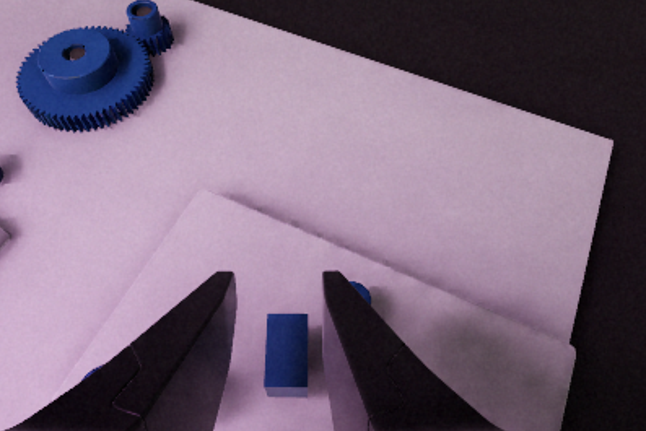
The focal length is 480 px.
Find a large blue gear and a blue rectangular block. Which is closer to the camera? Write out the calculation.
Large blue gear: at (78, 101), depth: about 22.1 cm
Blue rectangular block: at (285, 370), depth: about 13.3 cm
Comparison: 13.3 < 22.1
Answer: blue rectangular block
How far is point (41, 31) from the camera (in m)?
0.259
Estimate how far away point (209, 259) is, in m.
0.178
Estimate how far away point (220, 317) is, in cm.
9.7
